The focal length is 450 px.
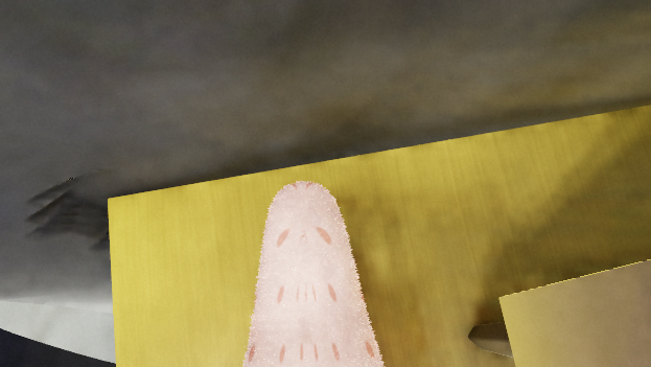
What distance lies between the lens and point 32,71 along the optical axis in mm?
246

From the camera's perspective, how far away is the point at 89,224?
41.0 centimetres

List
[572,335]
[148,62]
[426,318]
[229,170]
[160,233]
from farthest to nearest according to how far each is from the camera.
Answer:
1. [229,170]
2. [160,233]
3. [426,318]
4. [148,62]
5. [572,335]

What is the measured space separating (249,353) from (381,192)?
0.634 ft

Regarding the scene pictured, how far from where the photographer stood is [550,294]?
0.679ft

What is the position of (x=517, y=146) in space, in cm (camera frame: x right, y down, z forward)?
(16.7, -3.0, 42.1)

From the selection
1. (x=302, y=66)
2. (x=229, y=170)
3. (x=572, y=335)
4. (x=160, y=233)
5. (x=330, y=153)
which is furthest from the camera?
(x=330, y=153)

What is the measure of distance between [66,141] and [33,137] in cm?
2.0

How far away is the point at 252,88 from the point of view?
1.013ft

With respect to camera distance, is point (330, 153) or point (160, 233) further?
point (330, 153)

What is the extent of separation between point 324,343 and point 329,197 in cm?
9.0

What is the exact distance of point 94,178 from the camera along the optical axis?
37.1cm

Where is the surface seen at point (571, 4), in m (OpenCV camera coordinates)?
(0.123, -0.089, 0.252)

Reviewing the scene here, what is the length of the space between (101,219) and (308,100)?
0.25 m

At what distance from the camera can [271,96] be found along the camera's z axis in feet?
1.08

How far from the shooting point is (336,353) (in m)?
0.26

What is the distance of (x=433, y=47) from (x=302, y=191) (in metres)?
0.11

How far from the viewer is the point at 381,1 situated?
21.6 cm

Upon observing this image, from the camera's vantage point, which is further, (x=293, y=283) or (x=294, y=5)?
(x=293, y=283)

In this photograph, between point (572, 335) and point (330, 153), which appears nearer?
point (572, 335)

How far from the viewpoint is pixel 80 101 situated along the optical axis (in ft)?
0.94

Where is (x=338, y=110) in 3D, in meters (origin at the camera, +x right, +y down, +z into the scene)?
(0.008, -0.057, 0.372)

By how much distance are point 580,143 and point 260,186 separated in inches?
11.11
